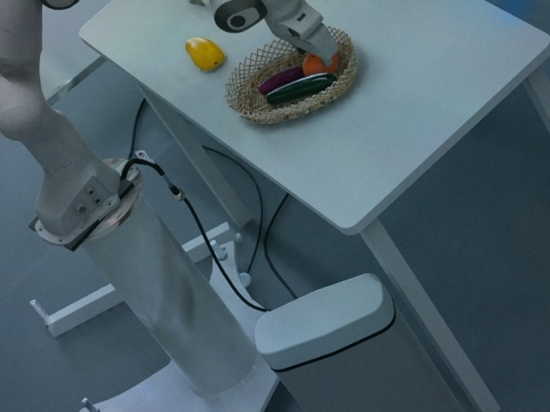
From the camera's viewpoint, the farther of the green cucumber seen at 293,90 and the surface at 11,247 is the surface at 11,247.
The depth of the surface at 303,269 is 5.31 meters.
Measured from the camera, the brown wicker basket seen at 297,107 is 4.44 meters away.
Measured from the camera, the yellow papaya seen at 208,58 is 4.72 meters away.
